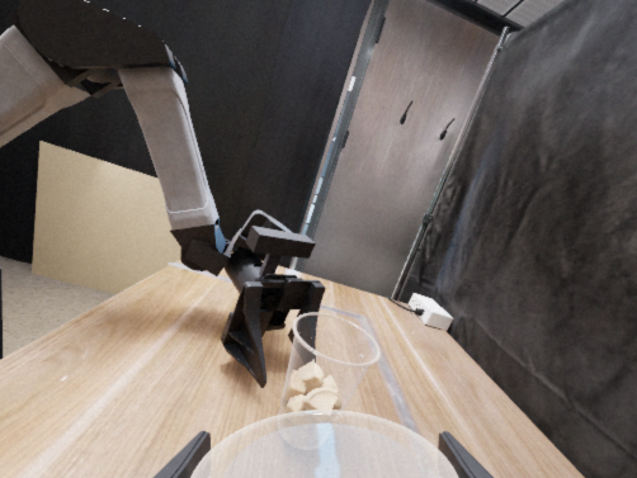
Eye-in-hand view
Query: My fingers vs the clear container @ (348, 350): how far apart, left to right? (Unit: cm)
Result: Right: 2.5 centimeters.
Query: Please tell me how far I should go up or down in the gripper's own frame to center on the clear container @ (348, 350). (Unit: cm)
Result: Down: 5.1 centimeters.
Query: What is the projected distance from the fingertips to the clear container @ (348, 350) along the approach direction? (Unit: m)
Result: 0.239 meters.
